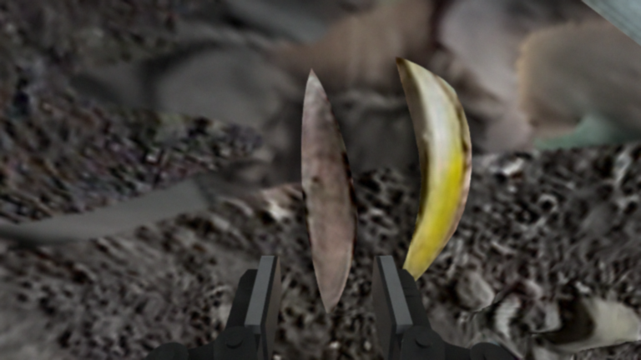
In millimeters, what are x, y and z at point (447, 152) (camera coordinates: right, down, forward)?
(59, -13, 175)

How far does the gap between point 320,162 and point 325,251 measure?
0.05m

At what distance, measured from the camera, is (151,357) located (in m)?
0.11

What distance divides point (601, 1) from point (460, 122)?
71 millimetres

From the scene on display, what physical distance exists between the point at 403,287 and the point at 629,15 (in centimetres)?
11.2

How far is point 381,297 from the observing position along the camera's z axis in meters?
0.14

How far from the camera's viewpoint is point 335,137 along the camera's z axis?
0.17 m

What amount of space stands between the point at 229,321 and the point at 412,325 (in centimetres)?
5.9

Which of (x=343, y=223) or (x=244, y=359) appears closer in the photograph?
(x=244, y=359)

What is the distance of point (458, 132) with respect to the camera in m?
0.18

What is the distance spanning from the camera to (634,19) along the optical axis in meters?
0.12

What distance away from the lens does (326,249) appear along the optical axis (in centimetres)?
19.4

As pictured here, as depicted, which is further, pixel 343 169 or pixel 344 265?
pixel 344 265

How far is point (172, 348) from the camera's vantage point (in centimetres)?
10.9

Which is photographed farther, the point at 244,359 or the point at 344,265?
the point at 344,265

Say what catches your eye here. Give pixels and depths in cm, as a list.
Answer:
- yellow leaf (437, 186): 17.8 cm
- brown leaf (325, 208): 18.5 cm

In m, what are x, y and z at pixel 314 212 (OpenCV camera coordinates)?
(-0.003, 0.016, 0.187)

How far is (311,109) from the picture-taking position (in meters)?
0.16
